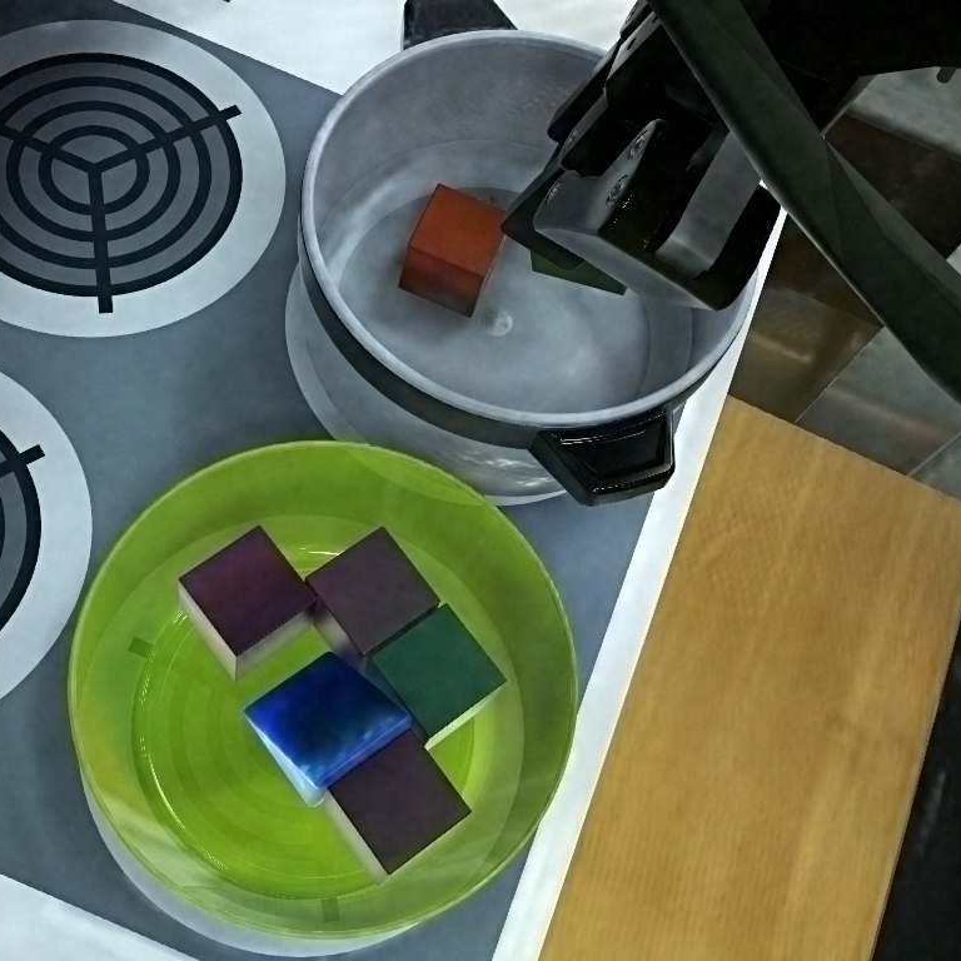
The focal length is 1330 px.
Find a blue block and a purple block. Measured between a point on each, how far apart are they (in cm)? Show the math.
Blue block: at (343, 703), depth ≈ 33.2 cm
Purple block: at (233, 583), depth ≈ 33.4 cm
Gap across the image ≈ 4.1 cm
Depth gap = 33.4 - 33.2 = 0.2 cm
Straight-line distance = √(gap across the image² + depth gap²) = √(4.1² + 0.2²) = 4.1 cm
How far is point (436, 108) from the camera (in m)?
0.396
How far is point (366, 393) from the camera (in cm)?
35.2
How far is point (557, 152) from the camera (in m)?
0.329
